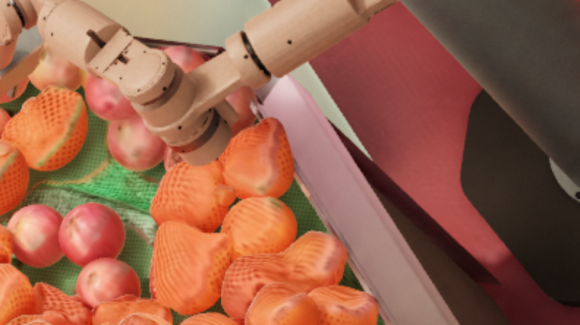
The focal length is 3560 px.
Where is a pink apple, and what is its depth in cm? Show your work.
Position in the image: (103, 271)
Edges: (76, 287), (135, 274)
Size in pixels = √((135 - 76)² + (287 - 274)²) = 60 px
True size ≈ 7.4 cm
Depth = focal length × true size / size in pixels = 3560 × 7.4 / 60 = 439.1 cm
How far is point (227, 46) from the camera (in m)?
3.956
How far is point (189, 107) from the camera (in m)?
3.964
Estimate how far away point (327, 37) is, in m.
3.923
